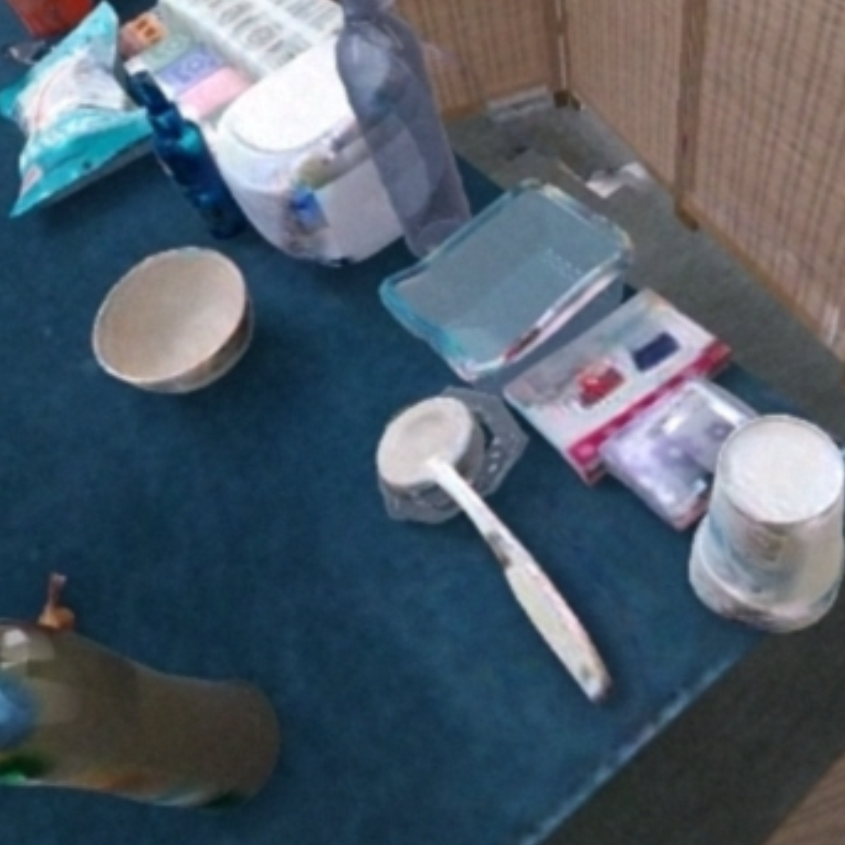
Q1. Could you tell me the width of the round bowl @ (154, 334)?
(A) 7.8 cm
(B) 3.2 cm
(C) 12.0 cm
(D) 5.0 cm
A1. C

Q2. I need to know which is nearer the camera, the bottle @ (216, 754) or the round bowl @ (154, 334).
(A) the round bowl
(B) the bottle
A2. B

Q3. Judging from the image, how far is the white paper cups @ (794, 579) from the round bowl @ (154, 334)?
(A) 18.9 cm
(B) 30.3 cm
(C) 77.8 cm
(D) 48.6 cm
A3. D

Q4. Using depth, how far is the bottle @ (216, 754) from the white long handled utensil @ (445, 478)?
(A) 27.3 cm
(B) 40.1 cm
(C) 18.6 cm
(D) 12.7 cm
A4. C

